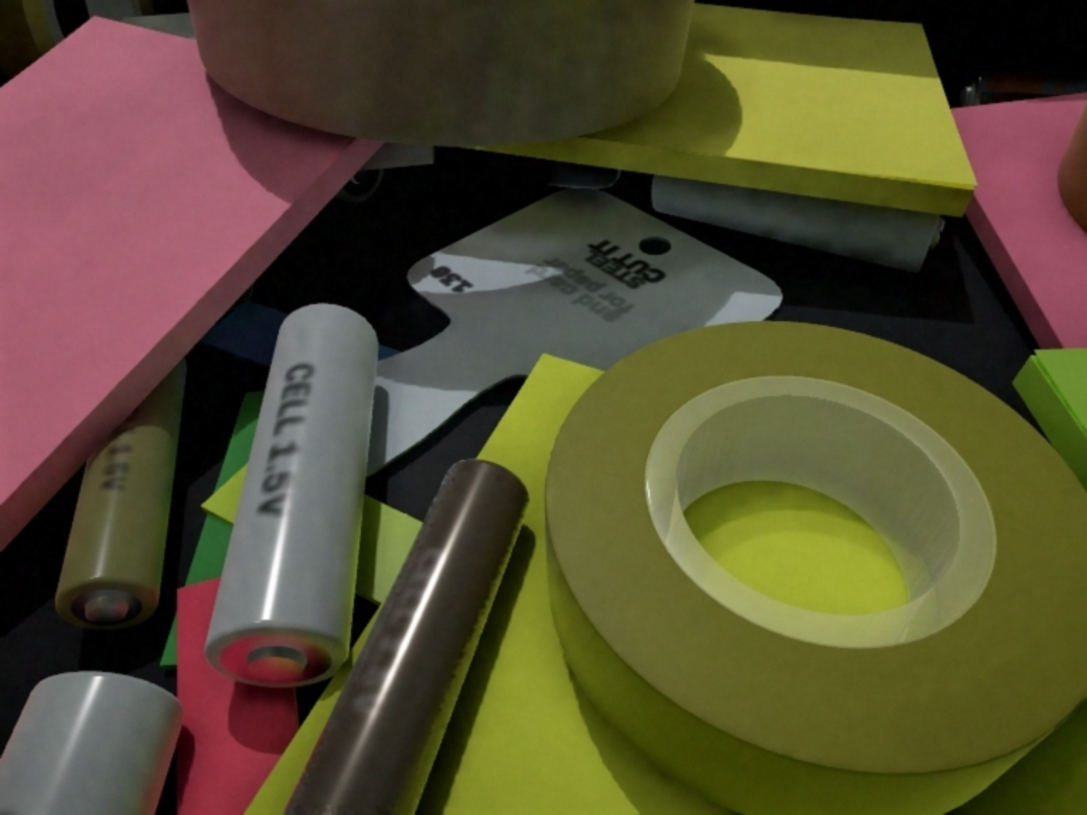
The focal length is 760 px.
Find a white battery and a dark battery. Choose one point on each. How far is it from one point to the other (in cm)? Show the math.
White battery: at (286, 483), depth ≈ 8.4 cm
Dark battery: at (449, 597), depth ≈ 7.4 cm
Gap in the image plane ≈ 2.2 cm
Depth gap = 8.4 − 7.4 = 1.0 cm
Straight-line distance = √(gap in the image plane² + depth gap²) = √(2.2² + 1.0²) = 2.4 cm
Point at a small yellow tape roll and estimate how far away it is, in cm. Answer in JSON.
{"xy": [749, 674], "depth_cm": 6.2}
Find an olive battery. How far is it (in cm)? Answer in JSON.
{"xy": [104, 577], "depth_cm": 8.3}
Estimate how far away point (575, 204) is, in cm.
15.1
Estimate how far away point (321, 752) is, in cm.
6.4
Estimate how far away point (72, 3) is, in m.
0.192
